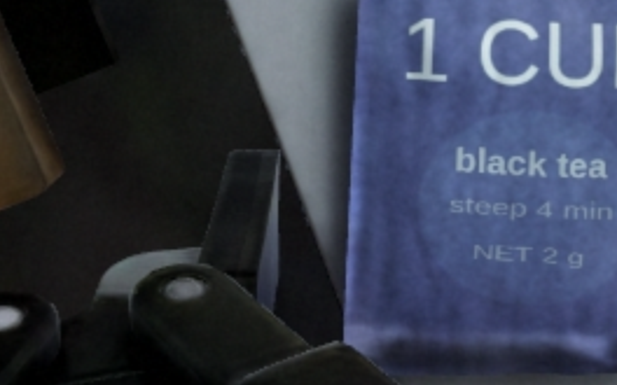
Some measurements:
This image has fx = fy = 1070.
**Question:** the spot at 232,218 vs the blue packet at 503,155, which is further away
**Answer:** the blue packet at 503,155

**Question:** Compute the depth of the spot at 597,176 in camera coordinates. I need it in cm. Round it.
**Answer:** about 20 cm

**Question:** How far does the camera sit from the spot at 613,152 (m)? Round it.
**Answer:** about 0.20 m

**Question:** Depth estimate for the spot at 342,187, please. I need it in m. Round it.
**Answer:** about 0.21 m

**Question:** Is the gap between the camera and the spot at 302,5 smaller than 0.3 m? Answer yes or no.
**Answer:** yes

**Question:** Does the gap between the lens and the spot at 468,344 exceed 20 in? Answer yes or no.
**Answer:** no

